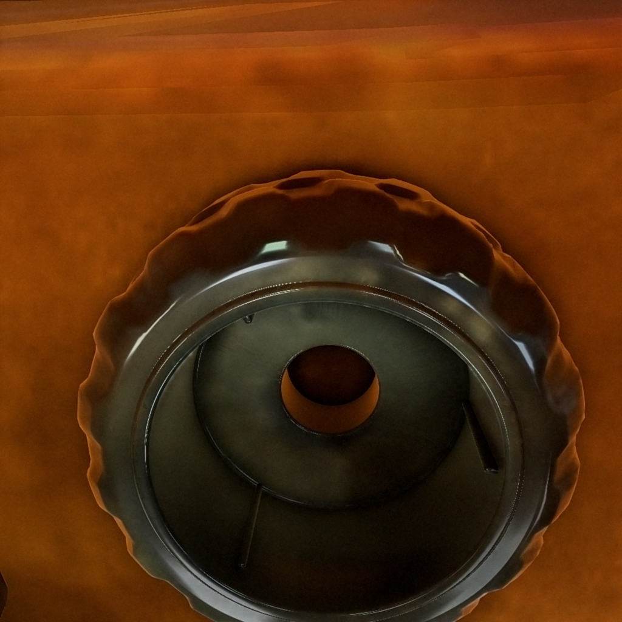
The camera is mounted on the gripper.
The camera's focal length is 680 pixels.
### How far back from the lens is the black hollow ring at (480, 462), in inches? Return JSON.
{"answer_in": 3.5}

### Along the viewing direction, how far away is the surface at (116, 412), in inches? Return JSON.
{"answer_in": 3.1}

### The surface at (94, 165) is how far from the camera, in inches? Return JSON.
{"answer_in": 4.0}

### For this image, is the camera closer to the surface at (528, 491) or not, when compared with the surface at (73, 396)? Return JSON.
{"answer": true}

